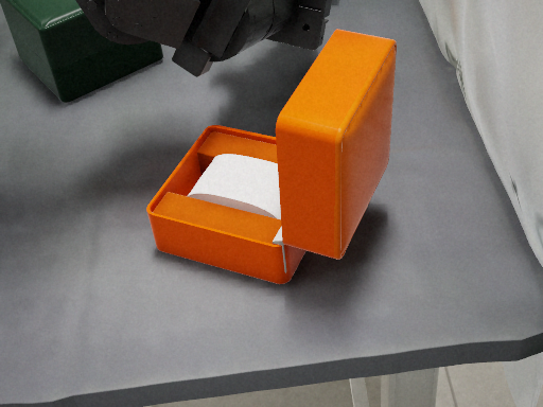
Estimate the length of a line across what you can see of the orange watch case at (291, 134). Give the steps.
True size ≈ 17.1 cm
Edge pixels: (226, 269), (343, 30)
Apparent size = √((343 − 226)² + (269 − 30)²) = 266 px
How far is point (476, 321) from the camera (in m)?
0.495
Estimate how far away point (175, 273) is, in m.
0.544
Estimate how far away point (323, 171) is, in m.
0.439
